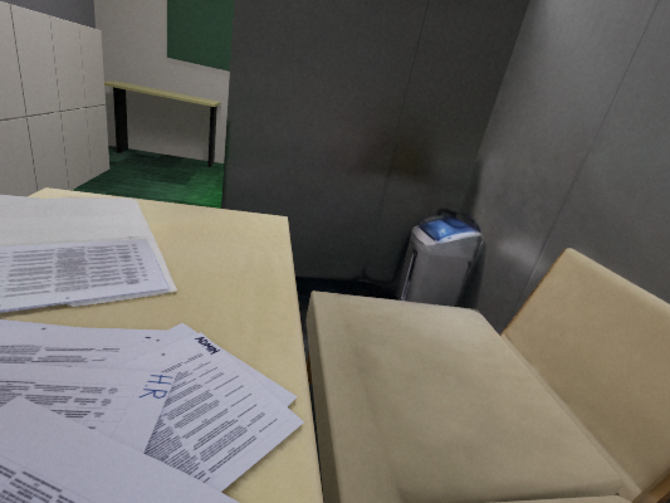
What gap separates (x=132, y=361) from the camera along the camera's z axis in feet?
1.475

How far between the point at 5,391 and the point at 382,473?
642mm

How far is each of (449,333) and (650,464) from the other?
615mm

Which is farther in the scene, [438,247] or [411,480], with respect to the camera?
[438,247]

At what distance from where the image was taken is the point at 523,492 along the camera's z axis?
748 millimetres

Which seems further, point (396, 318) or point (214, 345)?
point (396, 318)

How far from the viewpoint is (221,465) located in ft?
1.152

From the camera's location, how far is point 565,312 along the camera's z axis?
127.3 cm

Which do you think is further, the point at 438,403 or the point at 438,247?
the point at 438,247

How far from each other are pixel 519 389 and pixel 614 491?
30.0cm

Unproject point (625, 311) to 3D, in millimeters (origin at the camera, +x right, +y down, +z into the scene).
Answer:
(925, 191, 1088)

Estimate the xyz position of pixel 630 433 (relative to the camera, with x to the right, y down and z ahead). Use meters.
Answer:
(0.839, 0.516, 0.969)

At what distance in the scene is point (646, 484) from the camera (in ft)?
2.951

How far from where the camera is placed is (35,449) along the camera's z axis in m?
0.330

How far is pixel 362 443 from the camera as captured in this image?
783 millimetres

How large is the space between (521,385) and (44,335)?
1.167m

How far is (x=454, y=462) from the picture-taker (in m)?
0.783
